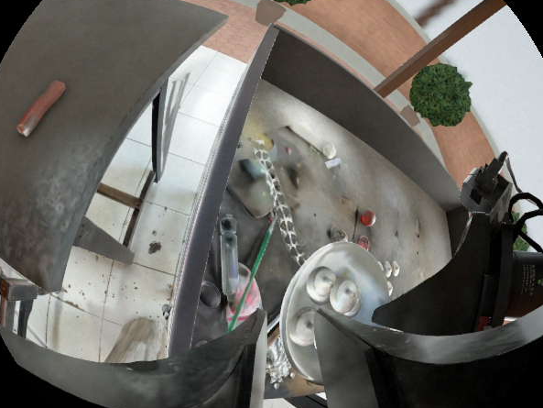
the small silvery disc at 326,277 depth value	140 mm
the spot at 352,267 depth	158 mm
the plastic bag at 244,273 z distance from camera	211 mm
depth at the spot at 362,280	159 mm
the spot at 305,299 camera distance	134 mm
